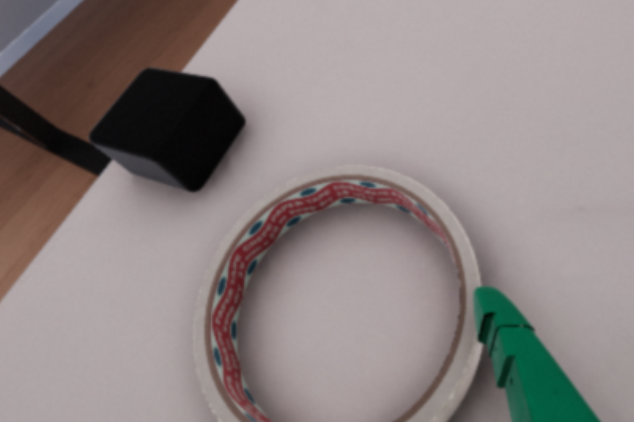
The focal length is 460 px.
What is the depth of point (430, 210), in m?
0.148
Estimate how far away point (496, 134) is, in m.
0.180
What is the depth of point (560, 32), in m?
0.201
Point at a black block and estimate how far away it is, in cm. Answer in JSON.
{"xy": [184, 119], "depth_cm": 18.6}
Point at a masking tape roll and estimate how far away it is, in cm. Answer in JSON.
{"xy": [211, 362], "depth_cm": 13.9}
